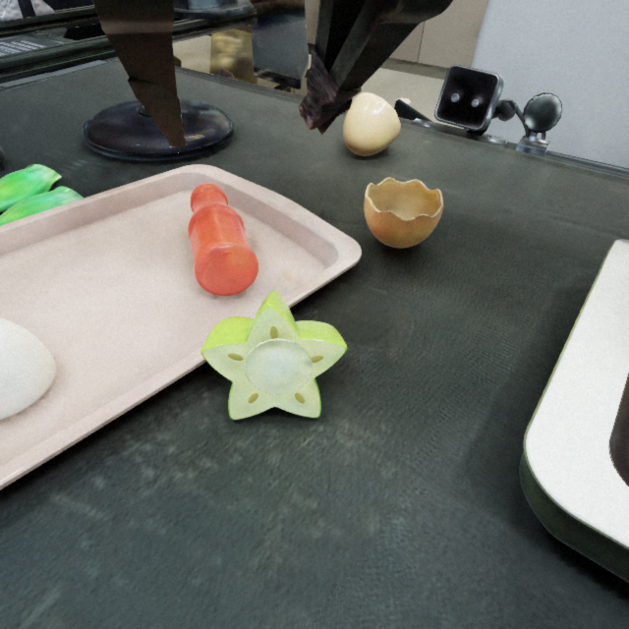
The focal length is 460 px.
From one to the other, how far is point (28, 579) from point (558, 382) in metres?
0.169

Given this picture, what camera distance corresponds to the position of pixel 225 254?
0.670 feet

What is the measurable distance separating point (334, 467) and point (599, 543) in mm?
79

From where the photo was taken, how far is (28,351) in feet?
0.549

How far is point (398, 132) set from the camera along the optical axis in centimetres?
34.7

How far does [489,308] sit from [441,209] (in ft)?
0.187

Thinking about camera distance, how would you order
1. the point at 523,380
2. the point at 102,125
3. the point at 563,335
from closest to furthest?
1. the point at 523,380
2. the point at 563,335
3. the point at 102,125

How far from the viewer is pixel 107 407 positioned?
159 millimetres

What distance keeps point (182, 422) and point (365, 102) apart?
26.9 cm

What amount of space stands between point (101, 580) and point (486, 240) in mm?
250

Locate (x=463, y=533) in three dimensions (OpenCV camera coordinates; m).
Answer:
(0.047, 0.069, 0.145)

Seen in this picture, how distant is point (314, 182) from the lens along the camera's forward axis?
0.324 meters

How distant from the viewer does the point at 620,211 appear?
0.309 meters

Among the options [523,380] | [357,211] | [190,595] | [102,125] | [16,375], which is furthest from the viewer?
[102,125]

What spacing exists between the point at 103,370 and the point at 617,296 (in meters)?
0.208

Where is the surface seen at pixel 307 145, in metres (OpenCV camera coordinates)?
(-0.006, -0.137, 0.372)

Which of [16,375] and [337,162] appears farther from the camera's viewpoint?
[337,162]

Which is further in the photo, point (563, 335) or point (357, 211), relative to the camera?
point (357, 211)

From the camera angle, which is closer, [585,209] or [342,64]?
[342,64]

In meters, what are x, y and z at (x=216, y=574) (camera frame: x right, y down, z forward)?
(-0.028, 0.075, 0.133)

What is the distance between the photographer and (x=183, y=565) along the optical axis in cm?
13.5

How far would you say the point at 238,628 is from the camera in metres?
0.123

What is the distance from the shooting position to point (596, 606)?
0.131 metres
